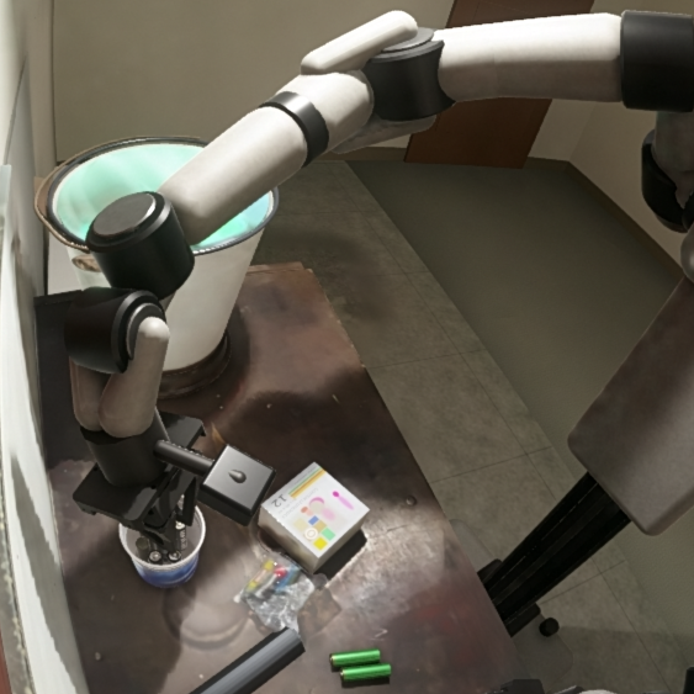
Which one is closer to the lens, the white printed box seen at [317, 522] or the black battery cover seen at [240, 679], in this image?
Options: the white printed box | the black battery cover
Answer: the black battery cover
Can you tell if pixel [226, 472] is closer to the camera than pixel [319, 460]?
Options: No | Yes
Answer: Yes
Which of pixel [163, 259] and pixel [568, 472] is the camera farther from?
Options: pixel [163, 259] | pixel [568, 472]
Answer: pixel [568, 472]
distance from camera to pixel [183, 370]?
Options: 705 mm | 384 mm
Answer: 705 mm
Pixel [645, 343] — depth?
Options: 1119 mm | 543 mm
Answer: 543 mm
